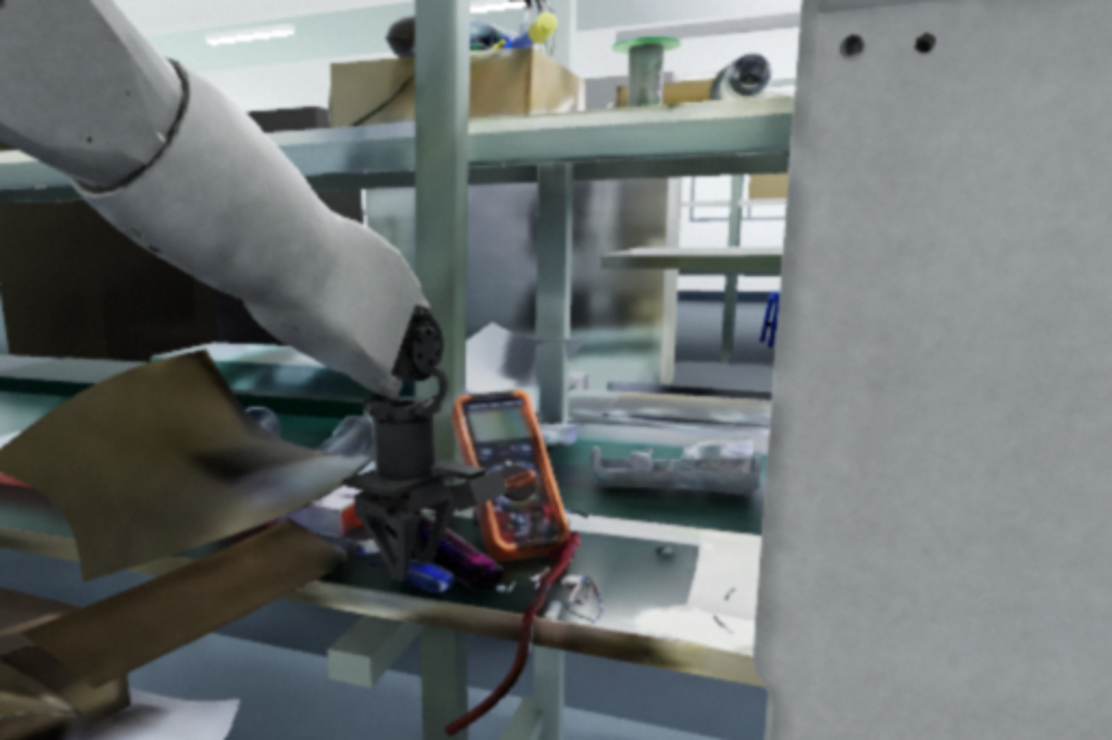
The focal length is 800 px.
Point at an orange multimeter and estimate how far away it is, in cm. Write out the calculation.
Position in the image: (488, 427)
Opposite edges: (483, 393), (529, 556)
Size in the image = sqrt((529 - 483)^2 + (556 - 393)^2) = 169 px
Physical size: about 18.8 cm
Depth = focal length * physical size / size in the image = 800 * 18.8 / 169 = 89.0 cm
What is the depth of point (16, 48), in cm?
36.8
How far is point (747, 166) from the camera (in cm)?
122.6
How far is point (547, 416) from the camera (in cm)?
138.5
